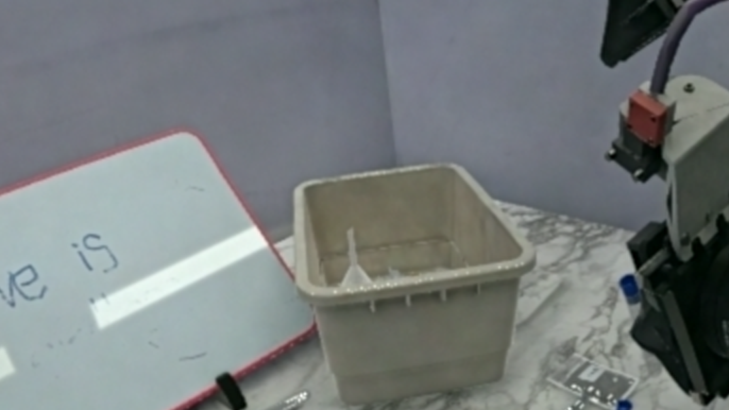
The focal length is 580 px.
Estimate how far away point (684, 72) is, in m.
0.686
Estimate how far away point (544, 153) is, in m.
0.903
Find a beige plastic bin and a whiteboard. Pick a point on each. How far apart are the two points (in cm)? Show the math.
Beige plastic bin: pixel (367, 358), depth: about 50.5 cm
Whiteboard: pixel (102, 314), depth: about 54.3 cm
Gap in the image plane: about 26.4 cm
Depth gap = 54.3 - 50.5 = 3.8 cm
Distance = sqrt(gap in the image plane^2 + depth gap^2) = sqrt(26.4^2 + 3.8^2) = 26.7 cm
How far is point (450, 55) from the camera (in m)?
0.969
